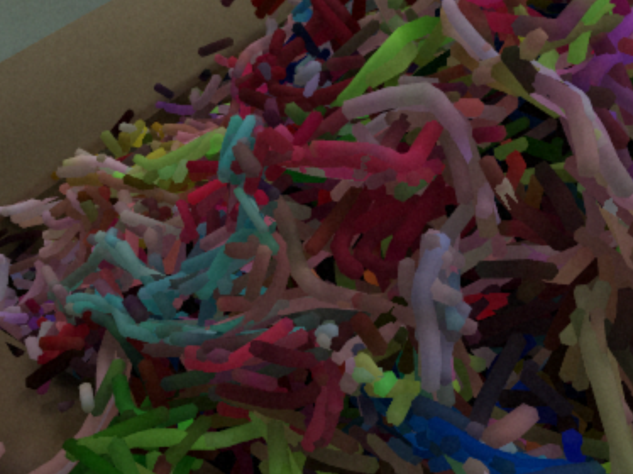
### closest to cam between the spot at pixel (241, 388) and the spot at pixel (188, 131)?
The spot at pixel (241, 388).

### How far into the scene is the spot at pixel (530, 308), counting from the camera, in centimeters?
18.4 cm.

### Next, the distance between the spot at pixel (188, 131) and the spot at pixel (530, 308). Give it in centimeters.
16.5 cm.

